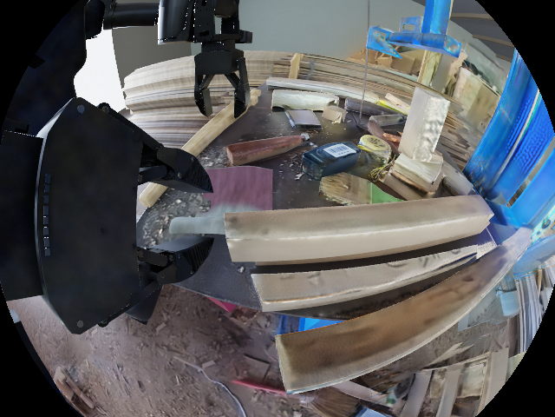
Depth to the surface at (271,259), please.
15.7 cm
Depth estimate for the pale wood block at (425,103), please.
19.8 cm
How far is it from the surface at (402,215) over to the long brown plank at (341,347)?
12.1 cm
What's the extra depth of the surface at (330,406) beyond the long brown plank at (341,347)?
40.0 cm
